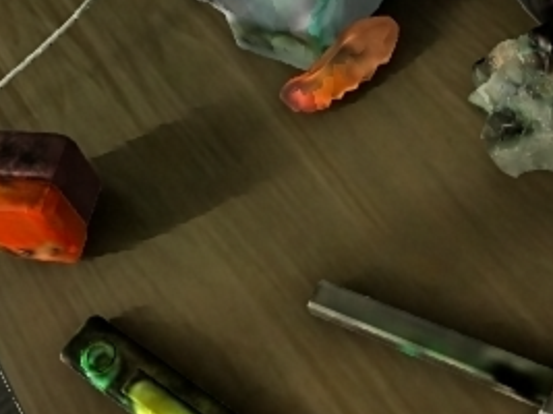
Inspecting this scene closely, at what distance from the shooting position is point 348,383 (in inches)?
14.48

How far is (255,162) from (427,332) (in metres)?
0.13

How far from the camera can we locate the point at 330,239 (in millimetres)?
404

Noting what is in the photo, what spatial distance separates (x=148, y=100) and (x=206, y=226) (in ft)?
0.28

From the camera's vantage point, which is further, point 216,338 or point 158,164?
point 158,164

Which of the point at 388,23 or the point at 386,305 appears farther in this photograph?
the point at 388,23

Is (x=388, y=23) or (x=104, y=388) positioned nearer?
(x=104, y=388)

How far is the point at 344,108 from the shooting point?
43.8 cm

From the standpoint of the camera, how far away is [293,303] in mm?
392

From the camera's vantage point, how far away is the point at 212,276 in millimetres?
407

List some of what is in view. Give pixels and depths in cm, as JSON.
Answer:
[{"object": "two-tone block", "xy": [32, 174], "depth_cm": 39.2}, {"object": "crumpled wrapper", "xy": [514, 94], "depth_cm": 39.6}, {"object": "dark green bar", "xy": [133, 375], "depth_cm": 37.6}]

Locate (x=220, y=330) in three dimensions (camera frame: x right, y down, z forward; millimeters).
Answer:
(-25, 55, 393)

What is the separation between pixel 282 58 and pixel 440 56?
7.9 cm

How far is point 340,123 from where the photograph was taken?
0.43 m

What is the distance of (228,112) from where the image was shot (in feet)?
1.48

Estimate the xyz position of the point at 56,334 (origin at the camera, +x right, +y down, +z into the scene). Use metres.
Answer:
(-0.100, 0.058, 0.410)

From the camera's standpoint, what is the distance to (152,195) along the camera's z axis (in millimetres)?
437

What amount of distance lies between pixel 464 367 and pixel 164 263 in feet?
0.49
